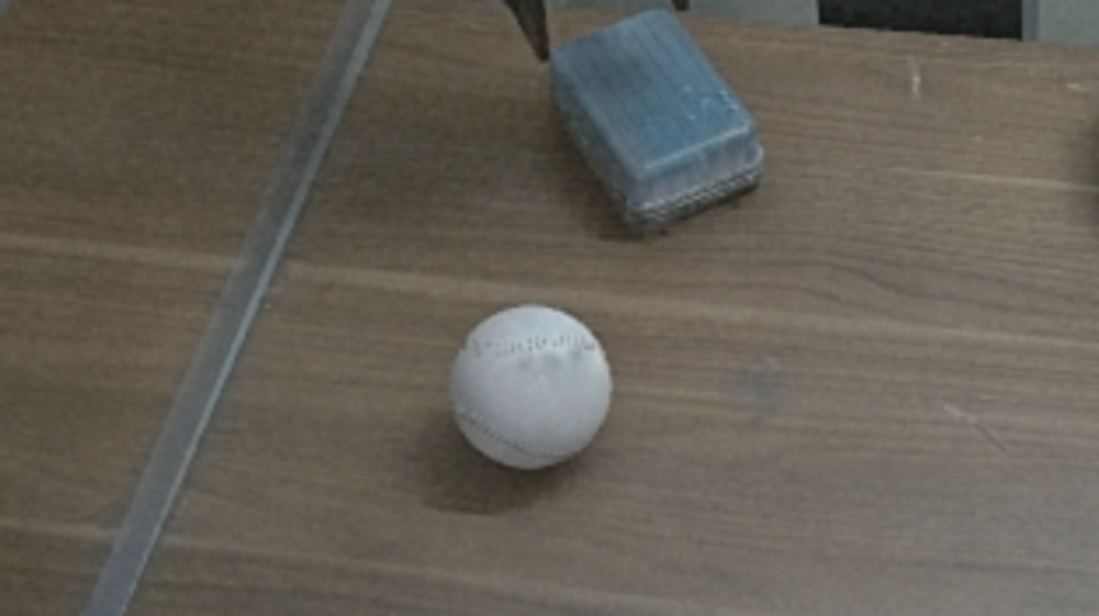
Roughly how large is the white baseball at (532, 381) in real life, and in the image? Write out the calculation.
Real span ≈ 7.2 cm
Endpoints: (532, 308), (532, 469)
Apparent span = 469 − 308 = 161 px
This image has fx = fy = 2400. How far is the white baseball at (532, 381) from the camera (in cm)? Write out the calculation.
Distance = focal length × real span ÷ apparent span = 2400 × 7.2 ÷ 161 = 107.3 cm
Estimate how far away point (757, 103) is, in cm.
130.1
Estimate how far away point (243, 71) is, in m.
1.354
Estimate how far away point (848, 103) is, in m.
1.296
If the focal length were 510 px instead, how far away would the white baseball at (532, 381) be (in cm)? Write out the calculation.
Distance = focal length × real span ÷ apparent span = 510 × 7.2 ÷ 161 = 22.8 cm
